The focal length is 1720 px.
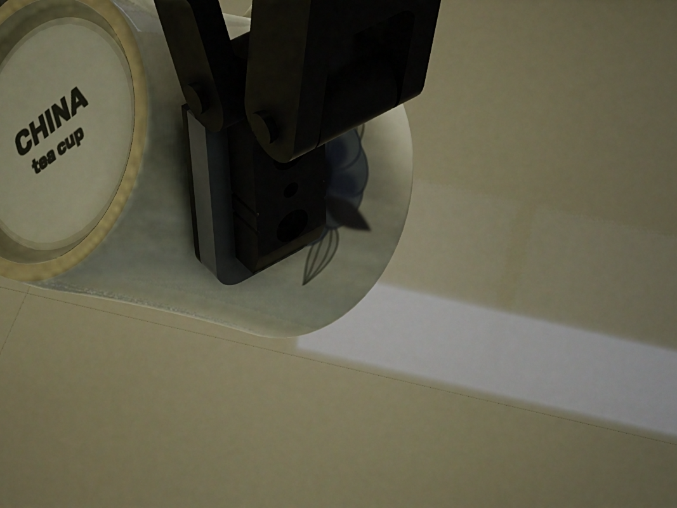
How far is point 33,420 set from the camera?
1.649 meters

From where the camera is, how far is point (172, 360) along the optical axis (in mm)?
1704

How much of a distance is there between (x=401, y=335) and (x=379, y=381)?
62 millimetres

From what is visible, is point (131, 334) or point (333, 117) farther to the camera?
point (131, 334)

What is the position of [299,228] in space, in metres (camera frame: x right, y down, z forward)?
(-0.007, -0.004, 0.287)

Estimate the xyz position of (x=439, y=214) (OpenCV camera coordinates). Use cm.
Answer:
(10.8, -4.3, 185.0)

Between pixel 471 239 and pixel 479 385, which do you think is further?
pixel 471 239

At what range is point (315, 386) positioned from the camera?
169.8 cm

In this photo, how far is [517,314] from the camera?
177.3cm

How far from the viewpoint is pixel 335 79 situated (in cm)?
24.6

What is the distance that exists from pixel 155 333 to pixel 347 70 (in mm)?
1492

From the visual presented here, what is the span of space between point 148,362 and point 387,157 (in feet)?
4.591

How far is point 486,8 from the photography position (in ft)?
6.756

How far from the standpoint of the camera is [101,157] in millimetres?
288

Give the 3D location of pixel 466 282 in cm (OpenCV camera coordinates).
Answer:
(13.3, 3.0, 179.3)

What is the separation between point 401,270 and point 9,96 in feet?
4.916

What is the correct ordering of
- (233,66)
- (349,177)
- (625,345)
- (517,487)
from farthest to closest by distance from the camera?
(625,345), (517,487), (349,177), (233,66)

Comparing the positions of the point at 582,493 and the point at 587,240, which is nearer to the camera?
the point at 582,493

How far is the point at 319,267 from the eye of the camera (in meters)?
0.317

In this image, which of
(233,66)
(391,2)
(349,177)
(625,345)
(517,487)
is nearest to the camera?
(391,2)

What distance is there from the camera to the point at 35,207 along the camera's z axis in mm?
297

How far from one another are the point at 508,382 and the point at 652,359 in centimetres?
15.3

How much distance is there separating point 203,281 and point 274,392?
4.567 ft
